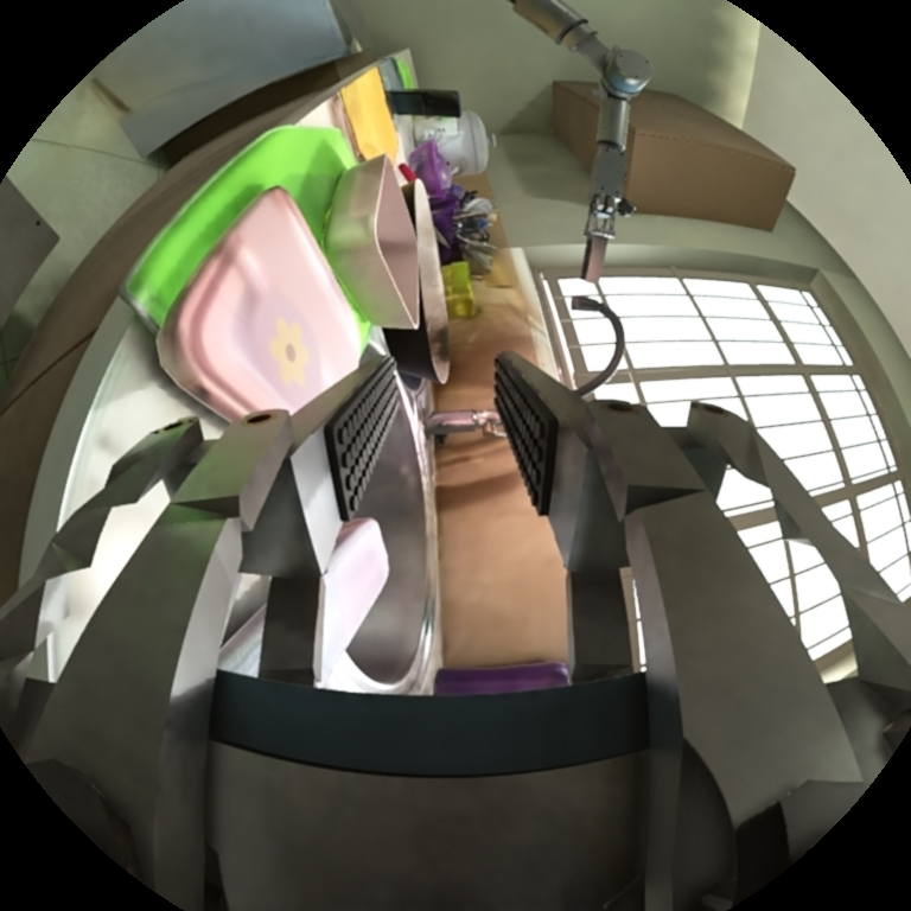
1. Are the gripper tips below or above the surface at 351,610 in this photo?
Above
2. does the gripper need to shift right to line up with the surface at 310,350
No
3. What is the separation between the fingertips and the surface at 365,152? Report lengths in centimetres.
42.3
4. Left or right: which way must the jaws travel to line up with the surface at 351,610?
left
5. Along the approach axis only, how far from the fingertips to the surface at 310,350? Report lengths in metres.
0.071
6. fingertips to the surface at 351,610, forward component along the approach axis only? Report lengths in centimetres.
0.9
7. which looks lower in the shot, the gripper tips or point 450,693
Point 450,693
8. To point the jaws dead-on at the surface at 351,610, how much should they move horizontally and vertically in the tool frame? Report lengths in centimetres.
left 5.6; down 13.2
